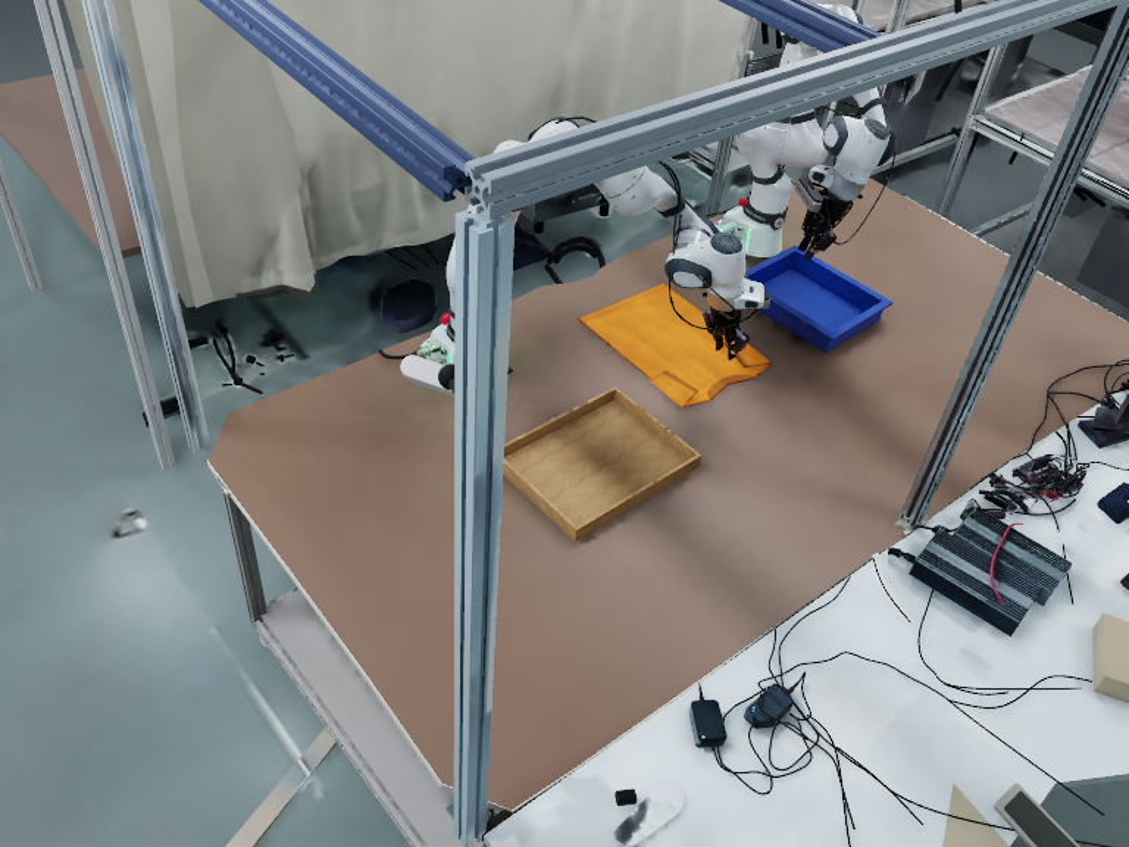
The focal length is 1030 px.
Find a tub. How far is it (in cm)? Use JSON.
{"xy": [831, 302], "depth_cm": 294.8}
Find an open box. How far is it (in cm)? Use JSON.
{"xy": [559, 466], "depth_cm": 237.8}
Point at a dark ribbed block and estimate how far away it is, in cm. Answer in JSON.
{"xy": [1023, 559], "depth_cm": 221.7}
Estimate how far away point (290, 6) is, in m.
2.630
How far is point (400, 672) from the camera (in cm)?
195.0
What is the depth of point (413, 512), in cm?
224.8
